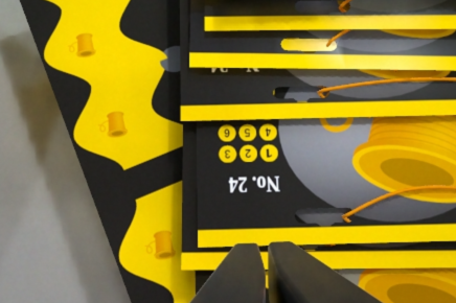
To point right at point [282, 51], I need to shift 2.8 cm right and 0.6 cm up.
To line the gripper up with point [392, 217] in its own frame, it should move 7.4 cm right and 6.2 cm down.
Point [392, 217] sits 18.0 cm from the gripper's fingertips.
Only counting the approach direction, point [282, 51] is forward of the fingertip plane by 19.0 cm.
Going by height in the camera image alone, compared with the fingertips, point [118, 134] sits higher.
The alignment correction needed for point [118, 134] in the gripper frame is 5.2 cm left and 3.5 cm down.
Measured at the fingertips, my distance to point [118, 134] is 20.4 cm.
